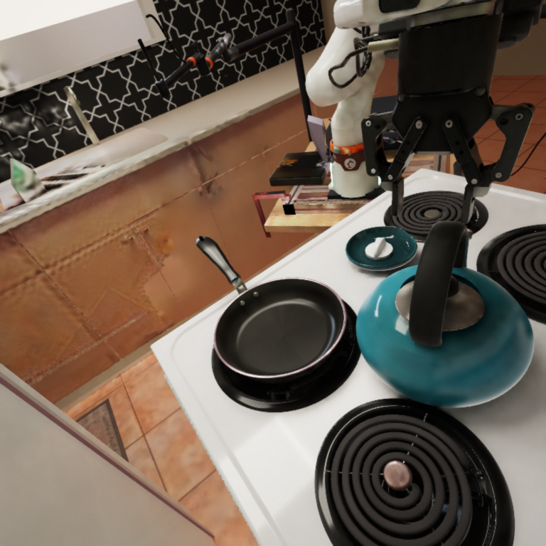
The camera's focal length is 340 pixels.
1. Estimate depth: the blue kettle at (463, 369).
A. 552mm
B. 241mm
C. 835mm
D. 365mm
D
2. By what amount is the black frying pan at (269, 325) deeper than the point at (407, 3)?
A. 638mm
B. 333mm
B
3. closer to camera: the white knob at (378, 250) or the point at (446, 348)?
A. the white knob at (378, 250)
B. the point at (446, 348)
B
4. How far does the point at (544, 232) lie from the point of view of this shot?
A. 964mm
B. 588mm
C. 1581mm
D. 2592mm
B
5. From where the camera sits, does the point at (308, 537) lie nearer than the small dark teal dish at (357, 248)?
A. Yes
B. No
A
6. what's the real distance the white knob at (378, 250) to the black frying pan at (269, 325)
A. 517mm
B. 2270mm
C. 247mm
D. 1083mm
C
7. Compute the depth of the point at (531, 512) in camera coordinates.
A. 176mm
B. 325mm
B
